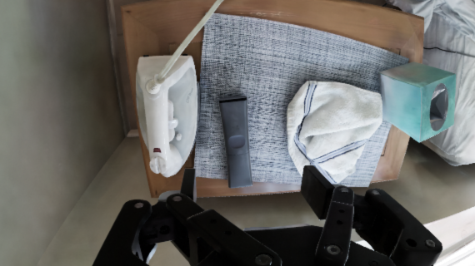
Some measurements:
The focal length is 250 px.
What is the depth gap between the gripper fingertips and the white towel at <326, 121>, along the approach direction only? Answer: about 27.0 cm
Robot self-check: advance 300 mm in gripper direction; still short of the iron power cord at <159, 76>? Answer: nope
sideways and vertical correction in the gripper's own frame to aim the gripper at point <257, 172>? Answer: right by 7.8 cm, down by 14.3 cm
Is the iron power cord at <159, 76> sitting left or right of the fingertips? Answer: left
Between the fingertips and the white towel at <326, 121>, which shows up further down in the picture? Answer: the fingertips
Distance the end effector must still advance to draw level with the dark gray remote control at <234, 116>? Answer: about 27.3 cm
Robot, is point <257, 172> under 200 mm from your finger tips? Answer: nope
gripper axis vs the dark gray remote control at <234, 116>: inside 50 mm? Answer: yep
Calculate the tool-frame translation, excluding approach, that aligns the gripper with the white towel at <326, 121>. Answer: right by 20.1 cm, down by 2.0 cm
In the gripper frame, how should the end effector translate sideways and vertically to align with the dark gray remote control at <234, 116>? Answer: right by 2.0 cm, down by 1.5 cm
